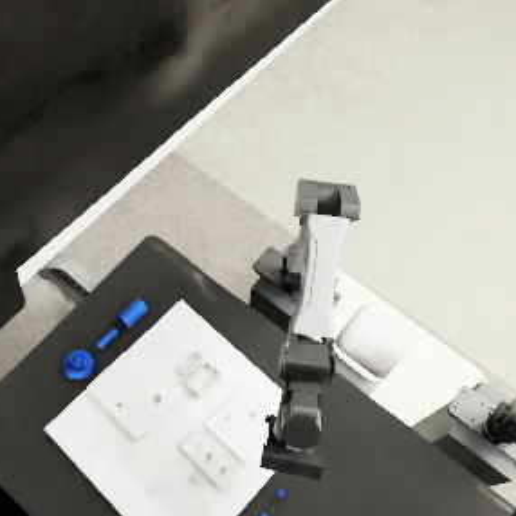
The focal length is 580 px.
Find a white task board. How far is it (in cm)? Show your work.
Location: (192, 428)
Edges: (112, 505), (253, 364)
Span in pixels = √((253 - 112)² + (505 - 364)²) = 199 px
True span ≈ 38.4 cm
Depth = focal length · true span / span in pixels = 580 · 38.4 / 199 = 111.9 cm
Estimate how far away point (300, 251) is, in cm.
106.4
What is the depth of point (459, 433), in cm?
116.1
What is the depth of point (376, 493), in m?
1.110
